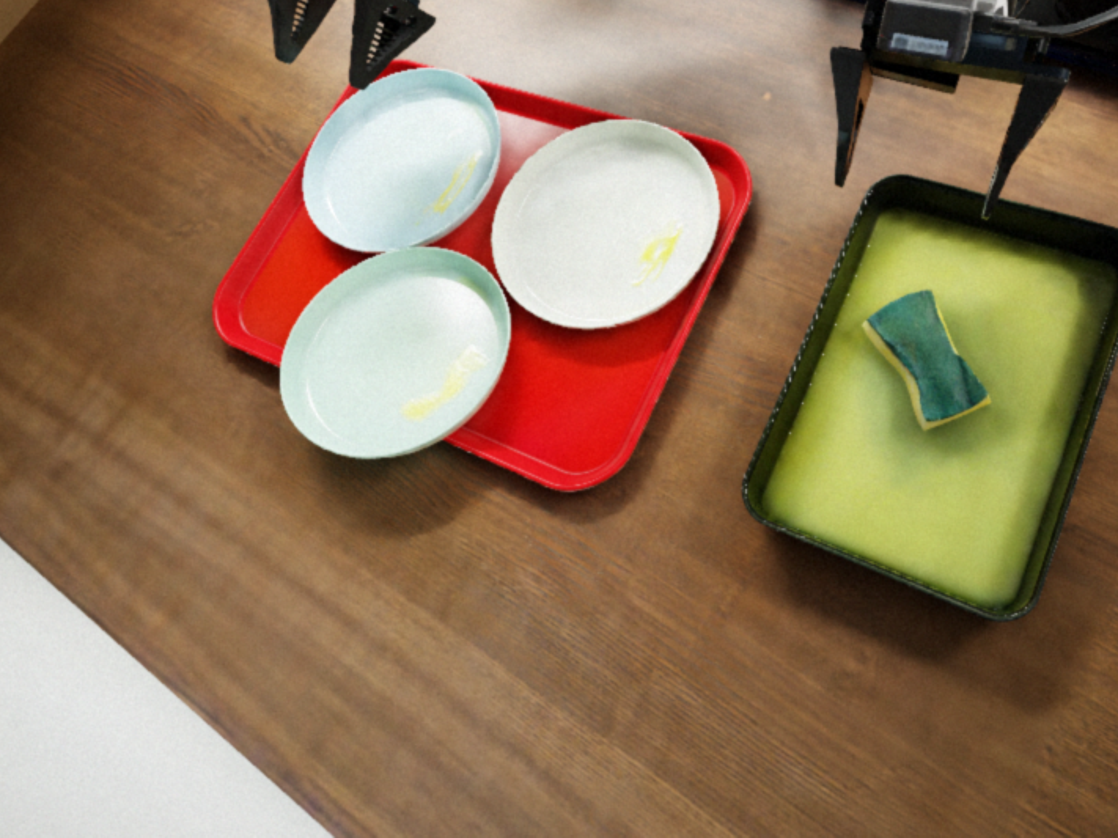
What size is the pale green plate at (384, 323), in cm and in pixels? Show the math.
Physical size: about 18.6 cm
Edge pixels: (286, 408), (505, 298)
Apparent size = sqrt((505 - 286)^2 + (408 - 298)^2) = 245 px
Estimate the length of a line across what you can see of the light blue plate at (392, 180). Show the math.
Physical size: about 18.5 cm
Edge pixels: (307, 210), (498, 115)
Apparent size = sqrt((498 - 307)^2 + (210 - 115)^2) = 213 px
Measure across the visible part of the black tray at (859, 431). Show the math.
Physical size: about 26.7 cm
Edge pixels: (879, 573), (1004, 198)
Apparent size = sqrt((1004 - 879)^2 + (573 - 198)^2) = 395 px
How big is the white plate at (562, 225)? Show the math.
Physical size: about 18.3 cm
Edge pixels: (494, 224), (718, 224)
Apparent size = 718 - 494 = 224 px
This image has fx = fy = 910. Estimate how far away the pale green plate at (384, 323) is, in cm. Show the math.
Distance = focal length * physical size / apparent size = 910 * 18.6 / 245 = 69.1 cm
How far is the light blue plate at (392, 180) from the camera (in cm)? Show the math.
Distance = focal length * physical size / apparent size = 910 * 18.5 / 213 = 79.0 cm
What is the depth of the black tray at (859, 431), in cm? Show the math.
Distance = focal length * physical size / apparent size = 910 * 26.7 / 395 = 61.5 cm
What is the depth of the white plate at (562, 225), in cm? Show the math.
Distance = focal length * physical size / apparent size = 910 * 18.3 / 224 = 74.3 cm
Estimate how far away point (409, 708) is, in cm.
62.1
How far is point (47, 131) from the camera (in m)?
0.939
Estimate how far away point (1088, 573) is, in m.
0.556
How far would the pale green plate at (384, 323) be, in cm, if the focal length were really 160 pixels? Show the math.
Distance = focal length * physical size / apparent size = 160 * 18.6 / 245 = 12.1 cm
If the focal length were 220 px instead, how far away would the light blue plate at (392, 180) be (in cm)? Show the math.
Distance = focal length * physical size / apparent size = 220 * 18.5 / 213 = 19.1 cm
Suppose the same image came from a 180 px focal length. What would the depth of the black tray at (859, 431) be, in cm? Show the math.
Distance = focal length * physical size / apparent size = 180 * 26.7 / 395 = 12.2 cm
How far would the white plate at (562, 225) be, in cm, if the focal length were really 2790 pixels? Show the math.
Distance = focal length * physical size / apparent size = 2790 * 18.3 / 224 = 227.9 cm
